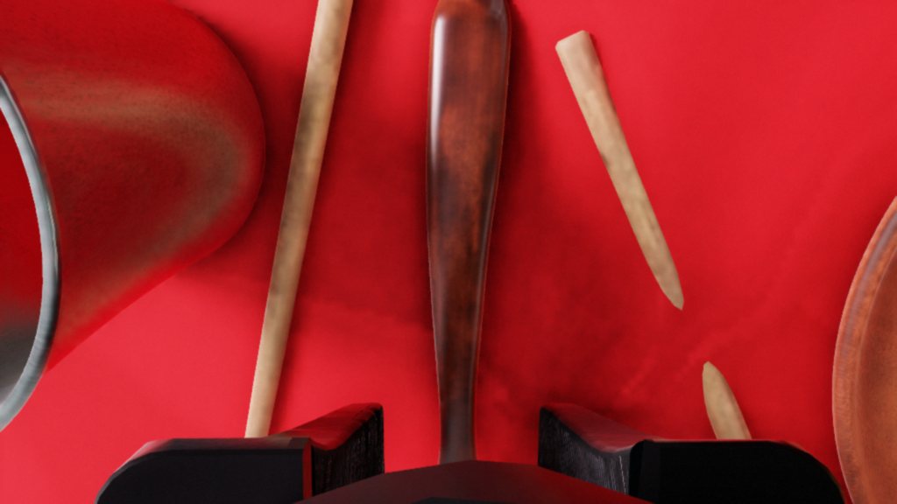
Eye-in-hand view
Centering the claw on the wooden chopstick at 311,151 means moving it 3.2 cm to the left and 6.4 cm up.
To be level with the wooden chopstick at 311,151, the gripper must still advance 0.7 cm.
The forward distance from the fingertips along the gripper's axis to the spot at 59,466 is 3.3 cm.
The separation between the fingertips and the spot at 189,10 measures 11.1 cm.
For the fingertips to be even with the spot at 418,59, the arm must advance 0.6 cm.
